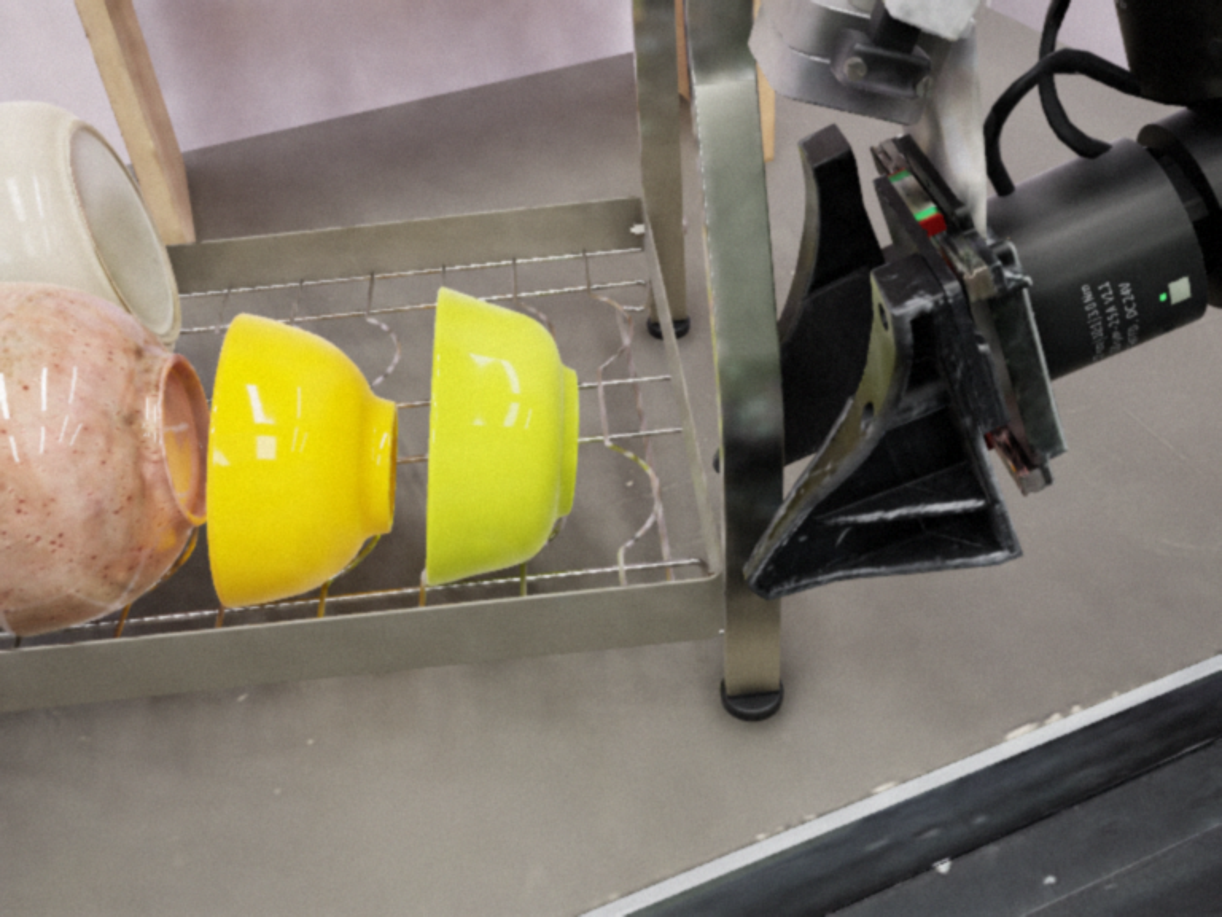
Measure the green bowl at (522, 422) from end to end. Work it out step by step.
Real size ≈ 9.6 cm
Edges: (498, 569), (508, 308)
Apparent size = √((508 − 498)² + (569 − 308)²) = 261 px
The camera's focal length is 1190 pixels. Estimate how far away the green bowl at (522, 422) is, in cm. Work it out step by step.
Distance from the camera = focal length × real size ÷ apparent size = 1190 × 9.6 ÷ 261 = 43.8 cm
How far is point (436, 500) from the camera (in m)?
0.403
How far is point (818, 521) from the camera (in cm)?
35.2
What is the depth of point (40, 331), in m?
0.402
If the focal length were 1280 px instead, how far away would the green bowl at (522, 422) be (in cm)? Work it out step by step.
Distance from the camera = focal length × real size ÷ apparent size = 1280 × 9.6 ÷ 261 = 47.1 cm
